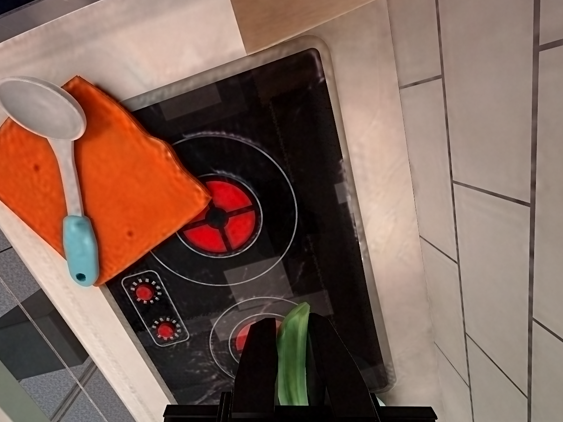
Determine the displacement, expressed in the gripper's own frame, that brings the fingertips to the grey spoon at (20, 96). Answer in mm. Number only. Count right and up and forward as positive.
-138, 120, 31
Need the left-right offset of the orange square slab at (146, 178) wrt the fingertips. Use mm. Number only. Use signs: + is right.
-85
